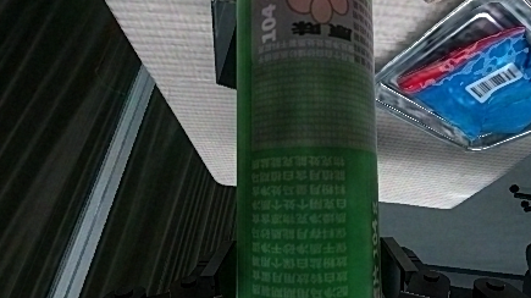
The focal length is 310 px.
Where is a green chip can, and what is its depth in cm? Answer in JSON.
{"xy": [287, 110], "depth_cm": 11.5}
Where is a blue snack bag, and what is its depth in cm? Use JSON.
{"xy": [515, 88], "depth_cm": 34.7}
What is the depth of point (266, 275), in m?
0.114
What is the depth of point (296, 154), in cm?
11.4
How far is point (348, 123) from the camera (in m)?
0.118
